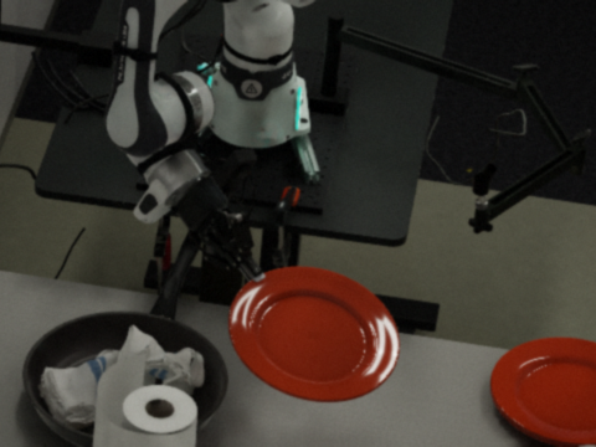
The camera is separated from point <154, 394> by 420 cm.
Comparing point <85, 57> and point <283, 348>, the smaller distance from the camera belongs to point <283, 348>.
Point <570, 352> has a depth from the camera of 476 cm.
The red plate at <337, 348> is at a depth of 446 cm.
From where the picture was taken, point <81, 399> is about 453 cm away.
